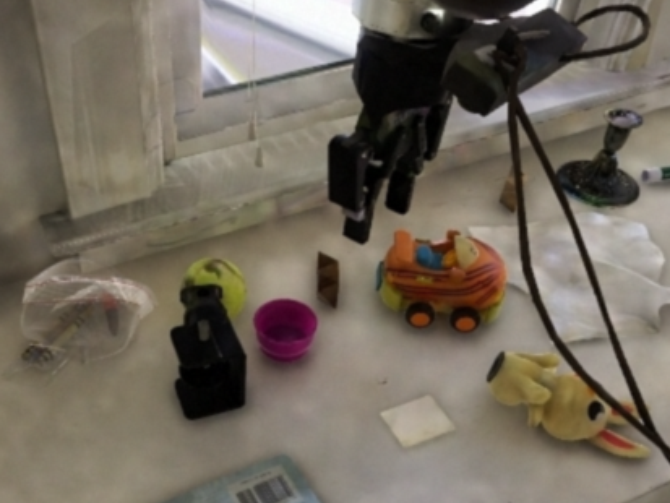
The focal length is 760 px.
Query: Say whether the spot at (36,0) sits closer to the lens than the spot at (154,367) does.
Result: yes
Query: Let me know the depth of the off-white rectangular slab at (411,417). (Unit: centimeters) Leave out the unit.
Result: 66.0
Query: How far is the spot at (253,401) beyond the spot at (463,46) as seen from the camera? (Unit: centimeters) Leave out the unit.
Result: 13.0
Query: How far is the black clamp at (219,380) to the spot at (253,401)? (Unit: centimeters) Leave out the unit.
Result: 4.7
